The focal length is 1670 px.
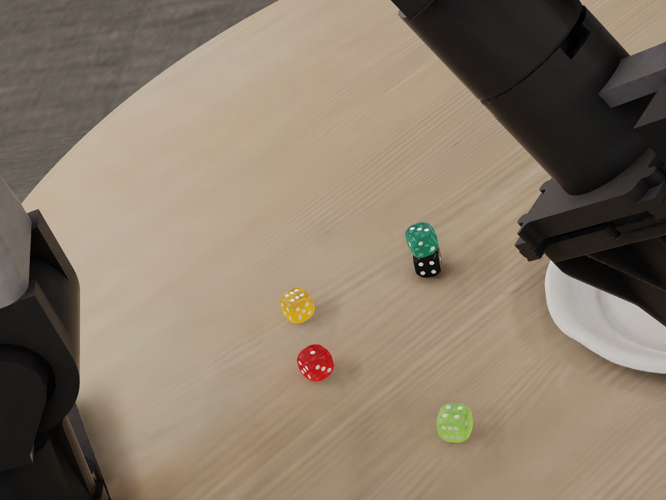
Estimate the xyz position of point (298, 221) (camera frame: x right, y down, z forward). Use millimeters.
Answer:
(-20, -17, 975)

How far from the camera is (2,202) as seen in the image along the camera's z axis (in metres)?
0.696

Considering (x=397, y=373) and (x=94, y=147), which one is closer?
(x=397, y=373)

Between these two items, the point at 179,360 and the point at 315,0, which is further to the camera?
the point at 315,0

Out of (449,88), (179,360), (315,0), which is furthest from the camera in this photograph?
(315,0)

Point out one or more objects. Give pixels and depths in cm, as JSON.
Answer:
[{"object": "lime green die", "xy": [449, 420], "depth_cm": 78.7}, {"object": "red die", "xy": [317, 361], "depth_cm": 84.4}, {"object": "yellow die", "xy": [298, 310], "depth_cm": 88.9}, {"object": "black die", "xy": [425, 266], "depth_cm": 89.9}]

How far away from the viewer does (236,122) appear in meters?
1.084

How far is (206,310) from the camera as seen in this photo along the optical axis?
92.3 centimetres

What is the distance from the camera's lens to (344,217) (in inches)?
38.14

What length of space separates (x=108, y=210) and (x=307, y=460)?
0.285 m

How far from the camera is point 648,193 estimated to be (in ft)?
2.121

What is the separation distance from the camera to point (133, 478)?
2.697 feet

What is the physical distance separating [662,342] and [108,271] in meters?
0.332

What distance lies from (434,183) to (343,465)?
23.5 centimetres

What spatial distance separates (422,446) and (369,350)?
0.083 metres

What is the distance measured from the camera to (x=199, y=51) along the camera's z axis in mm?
1174

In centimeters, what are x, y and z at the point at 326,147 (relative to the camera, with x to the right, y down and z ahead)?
(-0.4, -6.4, 103.5)

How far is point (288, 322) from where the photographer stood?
0.898m
